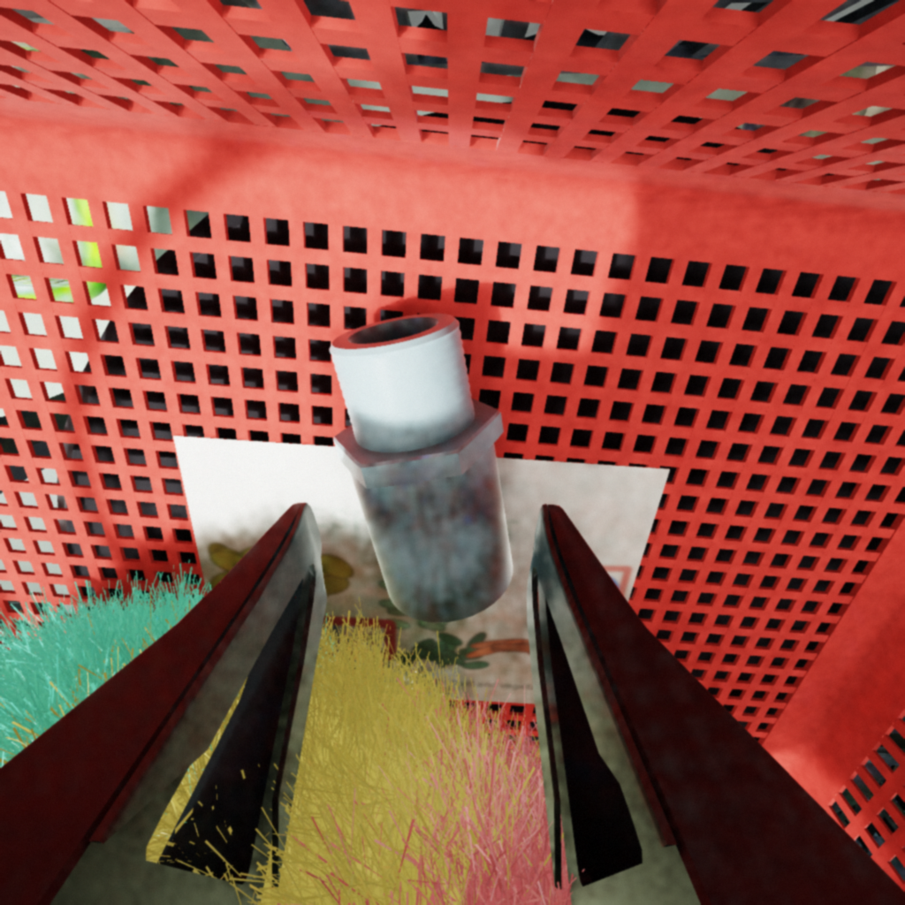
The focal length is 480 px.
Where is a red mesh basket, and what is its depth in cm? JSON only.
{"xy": [840, 711], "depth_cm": 15.9}
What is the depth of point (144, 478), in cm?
13.5
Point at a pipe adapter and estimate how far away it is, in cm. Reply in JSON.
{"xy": [440, 518], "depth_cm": 9.2}
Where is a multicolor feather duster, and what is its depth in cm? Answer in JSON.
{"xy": [360, 797], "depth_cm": 8.9}
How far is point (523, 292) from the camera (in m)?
0.103
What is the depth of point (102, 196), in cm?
9.5
